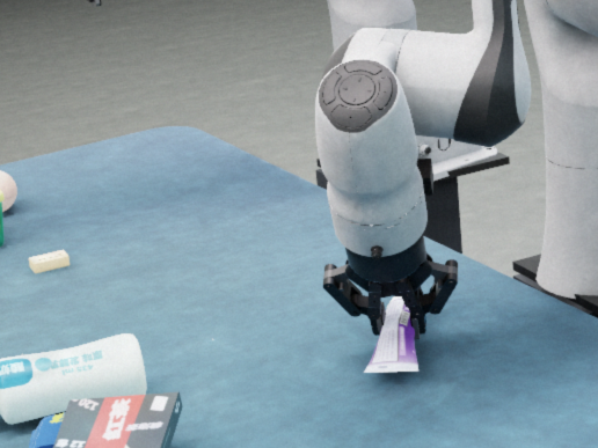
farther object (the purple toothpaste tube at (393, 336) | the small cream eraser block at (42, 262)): The small cream eraser block
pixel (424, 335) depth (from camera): 1.7 meters
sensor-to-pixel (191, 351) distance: 1.7 meters
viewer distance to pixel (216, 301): 1.9 meters
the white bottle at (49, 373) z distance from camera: 1.6 meters
